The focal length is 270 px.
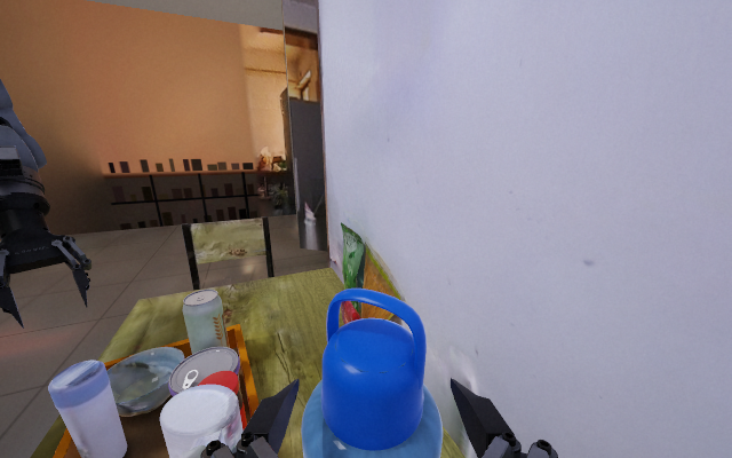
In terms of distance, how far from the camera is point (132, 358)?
1.659 feet

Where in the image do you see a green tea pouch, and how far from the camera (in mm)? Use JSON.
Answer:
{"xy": [355, 243], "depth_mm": 685}

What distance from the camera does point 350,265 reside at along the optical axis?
0.717 meters

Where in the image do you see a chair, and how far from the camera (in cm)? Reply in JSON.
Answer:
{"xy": [223, 246], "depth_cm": 122.7}

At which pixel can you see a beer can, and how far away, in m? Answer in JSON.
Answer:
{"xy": [200, 334], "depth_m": 0.498}

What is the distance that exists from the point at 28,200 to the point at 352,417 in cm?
59.5

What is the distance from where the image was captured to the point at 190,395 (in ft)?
1.052

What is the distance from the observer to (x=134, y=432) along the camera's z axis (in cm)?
43.3

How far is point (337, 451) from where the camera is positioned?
17.5 centimetres

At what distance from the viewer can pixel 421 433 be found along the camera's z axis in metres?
0.185

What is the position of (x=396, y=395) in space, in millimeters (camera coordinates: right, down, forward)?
(18, 100, 165)

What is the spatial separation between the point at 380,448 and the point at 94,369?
41.2 cm

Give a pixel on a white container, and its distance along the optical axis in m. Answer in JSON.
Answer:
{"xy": [95, 429], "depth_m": 0.361}

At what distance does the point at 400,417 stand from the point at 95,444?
0.460 meters

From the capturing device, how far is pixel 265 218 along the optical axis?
4.163 feet

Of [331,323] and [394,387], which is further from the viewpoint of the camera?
[331,323]

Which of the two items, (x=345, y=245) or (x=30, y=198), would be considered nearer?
(x=30, y=198)

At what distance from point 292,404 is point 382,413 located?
0.055 m

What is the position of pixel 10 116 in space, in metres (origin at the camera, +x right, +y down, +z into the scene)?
(-0.589, -0.187, 0.455)

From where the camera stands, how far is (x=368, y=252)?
2.143 feet

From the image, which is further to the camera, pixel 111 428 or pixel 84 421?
pixel 111 428
